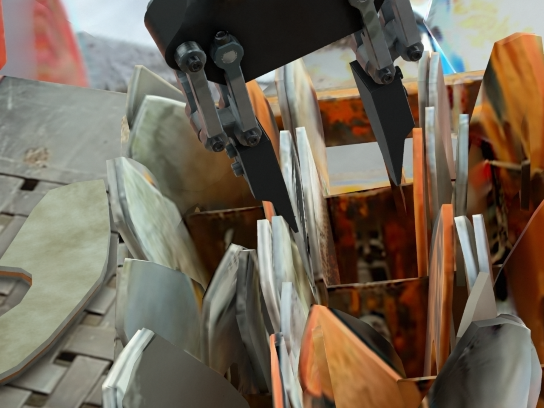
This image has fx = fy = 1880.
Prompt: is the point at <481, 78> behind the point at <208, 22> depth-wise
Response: yes

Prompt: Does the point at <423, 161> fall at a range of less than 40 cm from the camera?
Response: no

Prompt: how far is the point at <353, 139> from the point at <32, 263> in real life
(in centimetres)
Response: 22.3

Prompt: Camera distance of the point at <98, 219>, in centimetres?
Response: 114.2

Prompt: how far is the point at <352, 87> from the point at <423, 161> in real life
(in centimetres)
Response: 14.1

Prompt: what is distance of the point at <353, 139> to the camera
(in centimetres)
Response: 102.0

